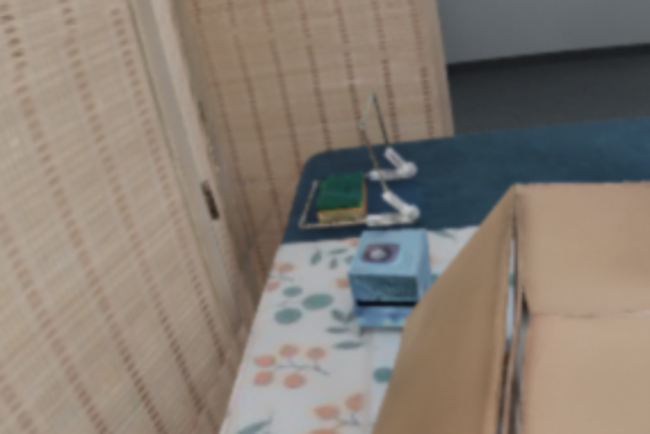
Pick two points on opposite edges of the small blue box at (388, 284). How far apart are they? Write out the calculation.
Physical size ≈ 10.4 cm
Edge pixels: (388, 230), (388, 326)
Size in the image = 326 − 230 = 96 px
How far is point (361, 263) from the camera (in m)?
0.585
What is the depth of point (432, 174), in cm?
89.9
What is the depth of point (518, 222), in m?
0.390
